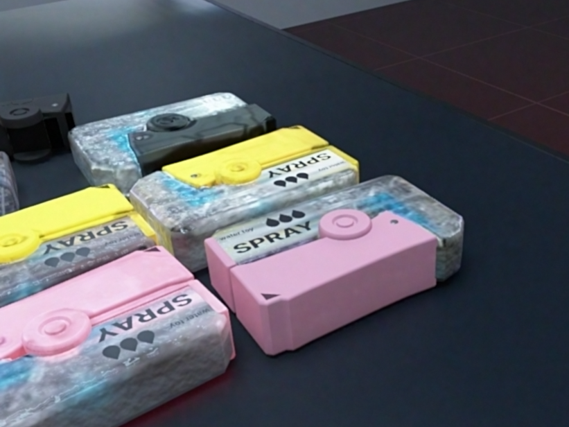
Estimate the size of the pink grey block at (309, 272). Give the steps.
Real size ≈ 9.4 cm
Endpoints: (224, 300), (463, 222)
Apparent size = √((463 − 224)² + (300 − 222)²) = 251 px
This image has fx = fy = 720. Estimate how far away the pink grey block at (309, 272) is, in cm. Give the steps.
Depth = focal length × real size ÷ apparent size = 720 × 9.4 ÷ 251 = 27.0 cm
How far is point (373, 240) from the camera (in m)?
0.265
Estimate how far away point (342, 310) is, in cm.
25.6
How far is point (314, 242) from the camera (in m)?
0.264
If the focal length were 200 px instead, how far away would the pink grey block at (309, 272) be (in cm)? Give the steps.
Depth = focal length × real size ÷ apparent size = 200 × 9.4 ÷ 251 = 7.5 cm
